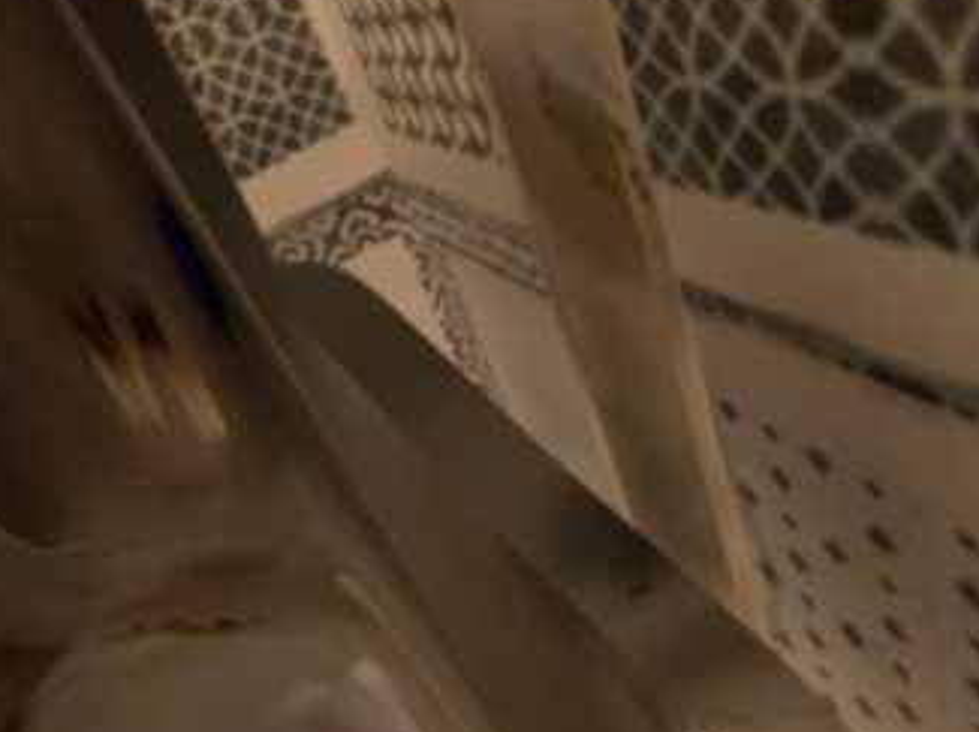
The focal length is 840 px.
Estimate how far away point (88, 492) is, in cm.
10.0
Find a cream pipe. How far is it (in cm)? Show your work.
Position in the image: (631, 338)
Edges: (533, 245), (659, 204)
Span in the image = √((659 - 533)² + (245 - 204)²) = 133 px
Physical span ≈ 1.8 cm
Depth = focal length × physical span / span in the image = 840 × 1.8 / 133 = 11.4 cm
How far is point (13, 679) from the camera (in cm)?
7.9
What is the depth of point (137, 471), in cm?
9.9
